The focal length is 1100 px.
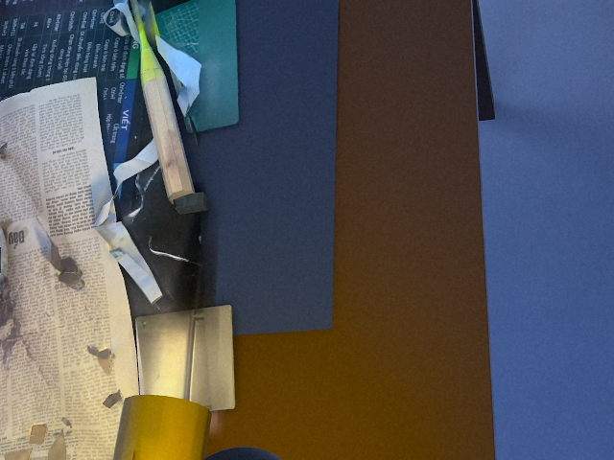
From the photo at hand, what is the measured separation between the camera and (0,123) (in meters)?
1.308

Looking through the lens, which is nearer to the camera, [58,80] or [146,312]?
[146,312]

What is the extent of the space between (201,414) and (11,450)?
0.216 meters

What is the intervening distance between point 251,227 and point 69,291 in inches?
8.22

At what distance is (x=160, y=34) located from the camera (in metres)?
1.338

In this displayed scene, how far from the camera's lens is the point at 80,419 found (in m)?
1.124

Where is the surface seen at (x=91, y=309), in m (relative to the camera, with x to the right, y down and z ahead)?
(-0.230, 0.085, 1.181)

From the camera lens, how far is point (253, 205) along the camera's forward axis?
3.952 ft

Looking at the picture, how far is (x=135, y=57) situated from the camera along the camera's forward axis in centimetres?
133.4

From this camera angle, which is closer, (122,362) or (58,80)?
(122,362)

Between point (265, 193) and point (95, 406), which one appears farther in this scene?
point (265, 193)

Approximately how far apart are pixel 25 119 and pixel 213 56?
0.234m

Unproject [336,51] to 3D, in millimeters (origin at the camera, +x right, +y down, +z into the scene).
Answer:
(34, -206, 1270)

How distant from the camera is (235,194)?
47.89 inches

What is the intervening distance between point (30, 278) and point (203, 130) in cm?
25.5

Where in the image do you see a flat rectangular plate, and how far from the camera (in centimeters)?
(198, 338), 114.3 centimeters

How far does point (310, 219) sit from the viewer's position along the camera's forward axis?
1.180 m

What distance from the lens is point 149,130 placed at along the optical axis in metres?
1.282
